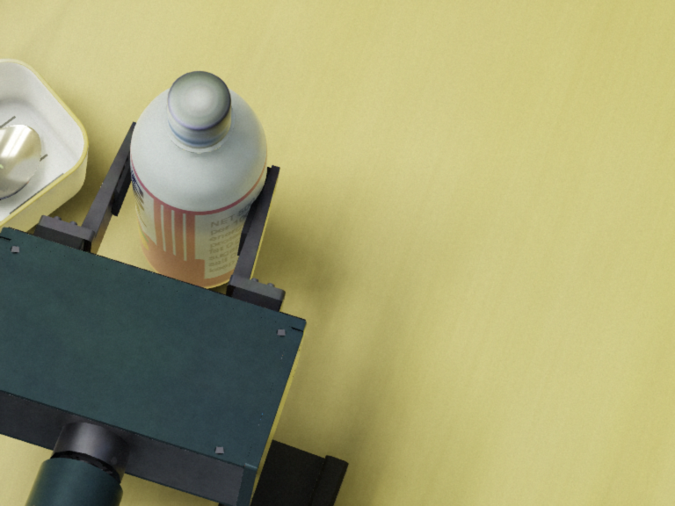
Measured from the camera, the surface at (23, 464) is 4.4 ft away.
Measured from the camera, the surface at (320, 234) is 4.5 ft away.
Measured from the camera, the surface at (516, 198) is 4.6 ft away.
Measured from the camera, the surface at (448, 414) is 4.4 ft away.
Measured from the camera, the surface at (591, 107) is 4.6 ft away.
Measured from the camera, the surface at (451, 259) is 4.5 ft away.
Measured point to point, the surface at (33, 240) and the surface at (23, 464) are 0.5 ft apart.
